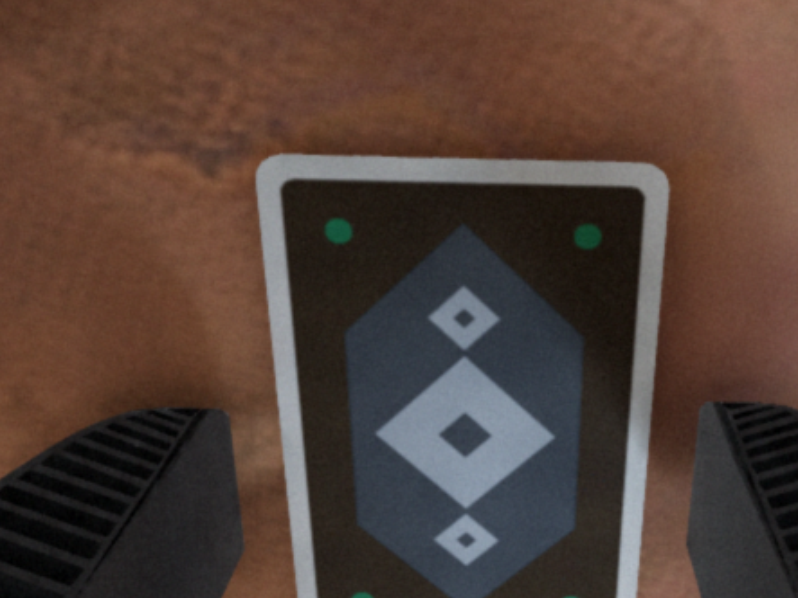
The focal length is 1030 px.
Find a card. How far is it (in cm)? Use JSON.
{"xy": [393, 285], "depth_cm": 14.0}
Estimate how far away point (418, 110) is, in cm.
13.2
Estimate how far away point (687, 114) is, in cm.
13.2
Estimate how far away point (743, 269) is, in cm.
14.2
